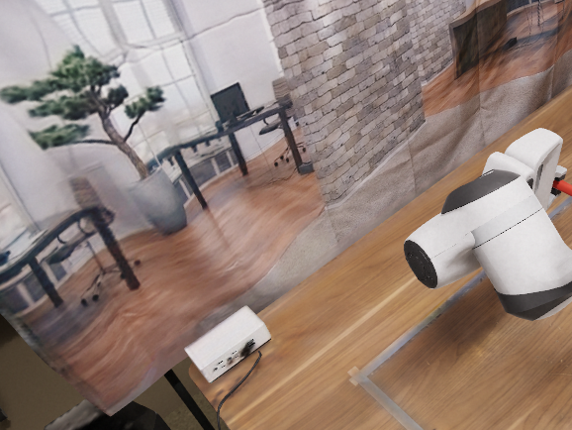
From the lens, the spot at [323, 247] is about 1.317 m away.
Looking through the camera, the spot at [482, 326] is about 1.041 m away.
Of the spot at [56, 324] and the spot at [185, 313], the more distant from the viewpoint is the spot at [185, 313].
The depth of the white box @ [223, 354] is 1.118 m.
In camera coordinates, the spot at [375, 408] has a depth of 0.984 m.
